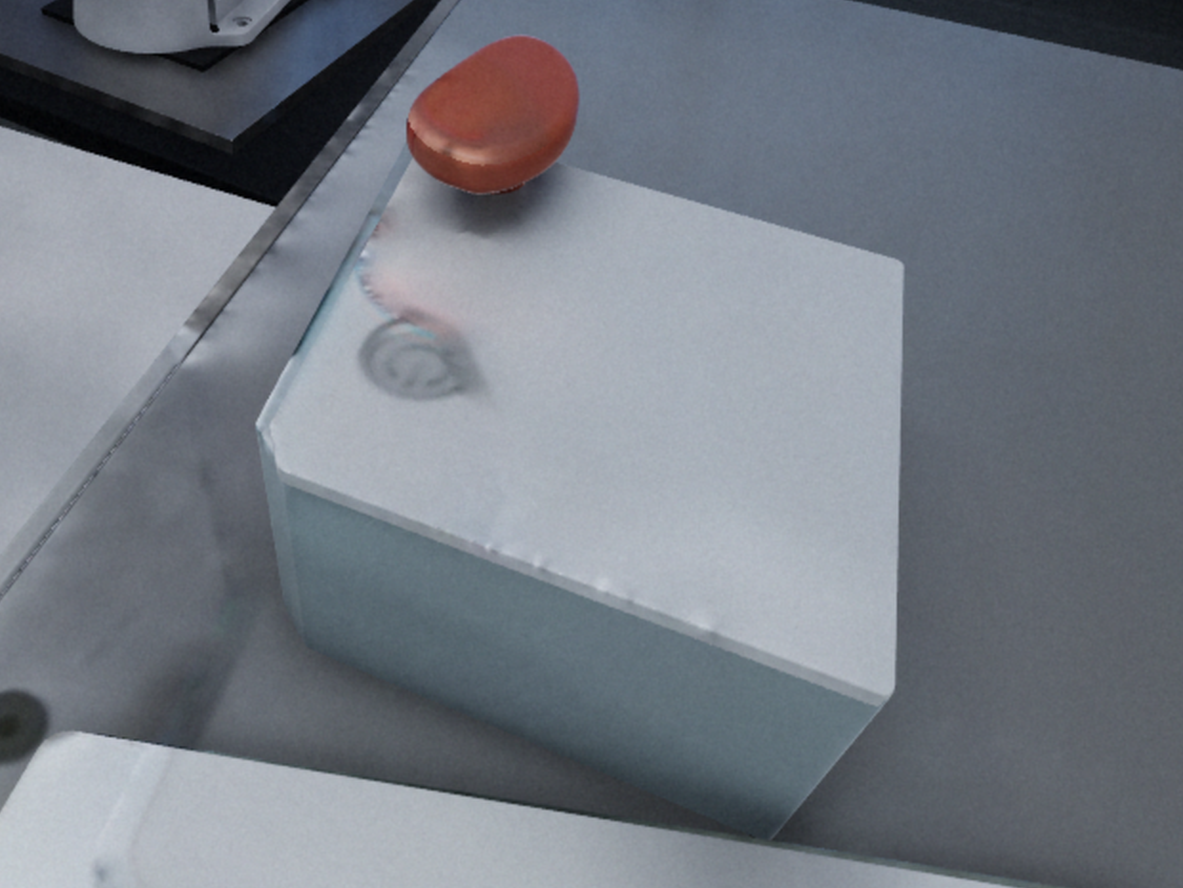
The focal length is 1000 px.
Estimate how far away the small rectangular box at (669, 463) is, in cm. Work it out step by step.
True size ≈ 11.4 cm
Edge pixels: (324, 294), (896, 575)
Size in the image = √((896 - 324)² + (575 - 294)²) = 637 px
Distance from the camera = focal length × true size / size in the image = 1000 × 11.4 / 637 = 17.9 cm
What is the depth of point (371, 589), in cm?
18.5
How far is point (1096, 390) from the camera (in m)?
0.281
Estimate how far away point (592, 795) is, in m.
0.199
